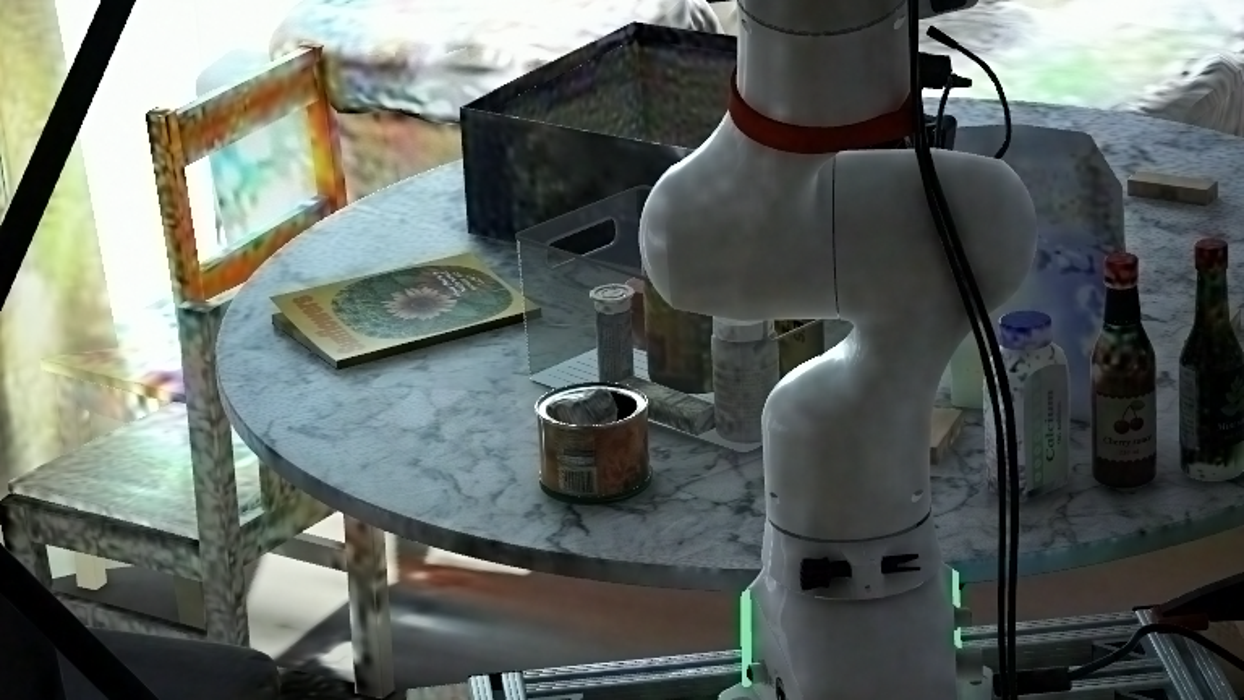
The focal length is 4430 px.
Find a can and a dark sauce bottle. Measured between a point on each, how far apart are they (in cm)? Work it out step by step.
Can: pixel (577, 435), depth ~ 331.6 cm
Dark sauce bottle: pixel (1223, 360), depth ~ 327.7 cm
Offset in the image plane ~ 48.2 cm
Depth offset = 331.6 - 327.7 = 3.9 cm
Straight-line distance = sqrt(offset in the image plane**2 + depth offset**2) = sqrt(48.2**2 + 3.9**2) = 48.4 cm
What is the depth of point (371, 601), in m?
4.657
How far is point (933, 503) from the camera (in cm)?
330.8
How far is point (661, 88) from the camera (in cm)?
403.8
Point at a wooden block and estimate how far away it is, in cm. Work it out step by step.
Position in the image: (1141, 185)
Edge pixels: (1127, 182), (1217, 194)
Size in pixels = sqrt((1217 - 1127)**2 + (194 - 182)**2) = 91 px
Physical size ~ 8.0 cm
Distance = focal length * physical size / size in pixels = 4430 * 8.0 / 91 = 389.5 cm
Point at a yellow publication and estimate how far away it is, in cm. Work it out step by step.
Position in the image: (451, 298)
Edge pixels: (290, 336), (510, 286)
Size in pixels = sqrt((510 - 290)**2 + (336 - 286)**2) = 226 px
Physical size ~ 19.6 cm
Distance = focal length * physical size / size in pixels = 4430 * 19.6 / 226 = 384.2 cm
